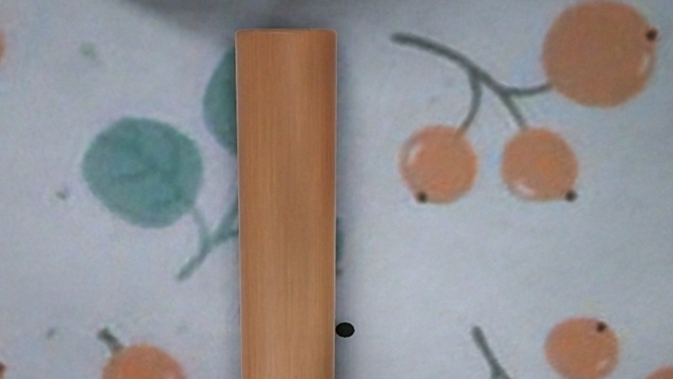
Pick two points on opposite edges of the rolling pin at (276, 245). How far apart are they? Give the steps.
Physical span ≈ 2.5 cm
Opposite edges: (239, 245), (335, 245)
Span in the image = 335 - 239 = 96 px
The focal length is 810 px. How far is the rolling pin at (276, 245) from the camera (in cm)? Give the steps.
Distance from the camera = focal length * physical span / span in the image = 810 * 2.5 / 96 = 21.1 cm
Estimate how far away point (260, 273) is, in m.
0.209
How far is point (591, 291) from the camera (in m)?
0.235
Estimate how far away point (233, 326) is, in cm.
23.8
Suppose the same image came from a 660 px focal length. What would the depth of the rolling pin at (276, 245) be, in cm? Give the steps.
Distance from the camera = focal length * physical span / span in the image = 660 * 2.5 / 96 = 17.2 cm
